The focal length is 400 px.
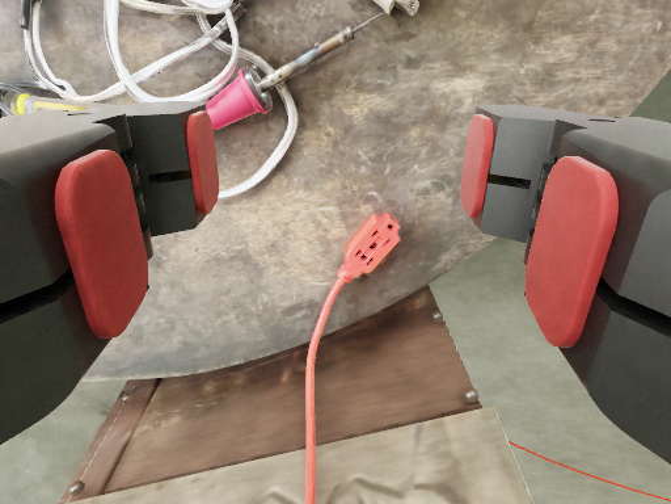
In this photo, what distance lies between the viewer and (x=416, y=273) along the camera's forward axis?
0.360 meters

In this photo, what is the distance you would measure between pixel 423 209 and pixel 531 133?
21.8 cm

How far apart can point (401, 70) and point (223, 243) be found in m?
0.199

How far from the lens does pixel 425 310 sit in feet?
1.502

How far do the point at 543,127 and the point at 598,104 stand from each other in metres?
0.247

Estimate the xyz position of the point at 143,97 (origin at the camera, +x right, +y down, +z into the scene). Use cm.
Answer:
(-12.9, -10.4, 26.9)

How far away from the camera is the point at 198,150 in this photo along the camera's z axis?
0.433ft

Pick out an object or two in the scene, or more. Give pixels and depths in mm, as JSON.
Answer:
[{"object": "red extension socket", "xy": [363, 248], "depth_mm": 325}]

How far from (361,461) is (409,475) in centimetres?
3.9

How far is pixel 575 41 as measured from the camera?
0.286 metres

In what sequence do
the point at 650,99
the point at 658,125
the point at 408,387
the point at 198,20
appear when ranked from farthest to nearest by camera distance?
the point at 650,99 → the point at 408,387 → the point at 198,20 → the point at 658,125

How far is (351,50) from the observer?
0.286 metres

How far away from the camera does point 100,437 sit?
46.0 centimetres

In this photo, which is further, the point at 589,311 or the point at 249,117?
the point at 249,117

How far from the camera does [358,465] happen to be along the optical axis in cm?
29.9

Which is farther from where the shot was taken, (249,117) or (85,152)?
(249,117)

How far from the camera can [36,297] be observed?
0.064m

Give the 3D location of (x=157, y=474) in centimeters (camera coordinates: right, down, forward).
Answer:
(-17.0, 21.2, 38.1)
